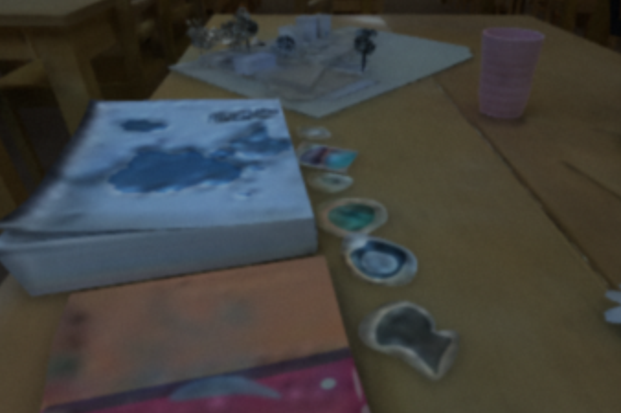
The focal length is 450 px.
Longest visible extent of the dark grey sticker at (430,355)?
about 2.5 in
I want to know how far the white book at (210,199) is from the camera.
about 14.0 in
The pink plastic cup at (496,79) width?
about 2.6 in
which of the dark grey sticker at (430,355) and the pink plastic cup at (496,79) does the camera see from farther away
the pink plastic cup
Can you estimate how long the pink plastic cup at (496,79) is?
about 4.8 in
